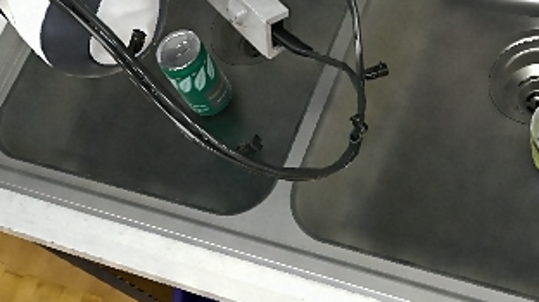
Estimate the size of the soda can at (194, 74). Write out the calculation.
True span ≈ 11.0 cm
Opposite edges: (167, 34), (219, 111)
Apparent span = √((219 - 167)² + (111 - 34)²) = 93 px
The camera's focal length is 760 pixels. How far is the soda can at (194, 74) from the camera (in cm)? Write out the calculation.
Depth = focal length · true span / apparent span = 760 · 11.0 / 93 = 89.9 cm
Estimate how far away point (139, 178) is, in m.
0.938
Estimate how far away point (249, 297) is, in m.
0.710
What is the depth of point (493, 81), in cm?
88.3
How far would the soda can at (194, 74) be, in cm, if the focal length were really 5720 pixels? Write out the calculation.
Depth = focal length · true span / apparent span = 5720 · 11.0 / 93 = 676.6 cm
